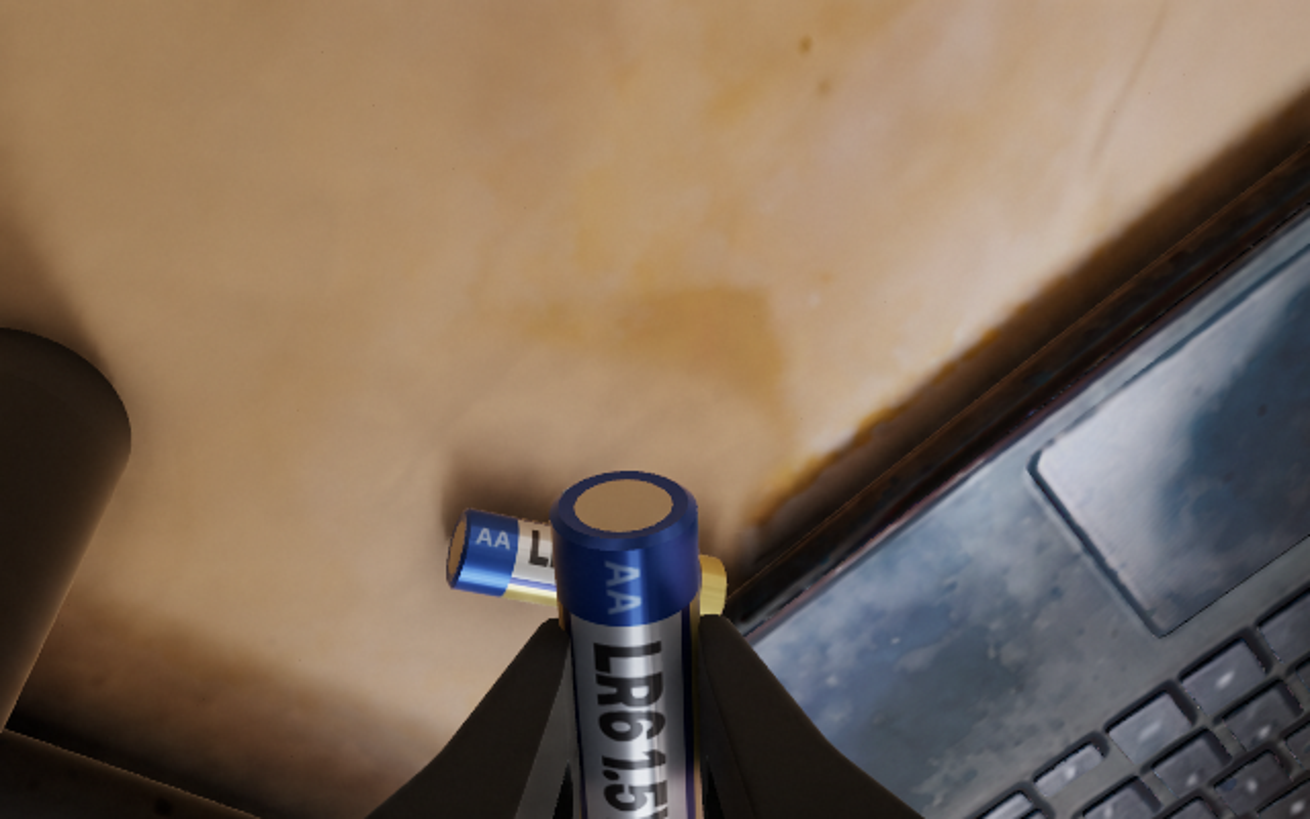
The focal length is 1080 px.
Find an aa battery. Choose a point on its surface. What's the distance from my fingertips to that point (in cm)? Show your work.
Where the fingertips would meet: pixel (636, 662), depth: about 11.6 cm
Aa battery: pixel (473, 555), depth: about 18.3 cm
Ahead = object depth - fingertip depth = 18.3 - 11.6 = 6.7 cm
Right of the fingertips: about -2.9 cm
Down from the fingertips: about -0.2 cm
Total distance = sqrt(ahead^2 + right^2 + down^2) = sqrt(6.7^2 + (-2.9)^2 + (-0.2)^2) = 7.3 cm
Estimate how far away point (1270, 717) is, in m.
0.244
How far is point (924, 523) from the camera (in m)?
0.198
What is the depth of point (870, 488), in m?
0.203
